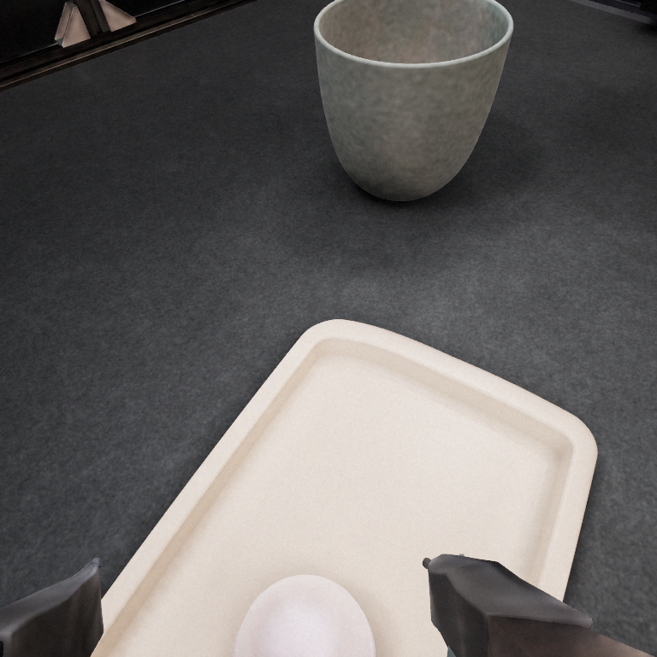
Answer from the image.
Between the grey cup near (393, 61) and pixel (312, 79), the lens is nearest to the grey cup near (393, 61).
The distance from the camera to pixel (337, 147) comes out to 301mm.
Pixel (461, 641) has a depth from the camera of 82mm.
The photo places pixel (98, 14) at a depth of 461mm.
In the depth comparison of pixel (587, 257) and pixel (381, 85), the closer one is pixel (381, 85).
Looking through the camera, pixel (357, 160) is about 292mm away.
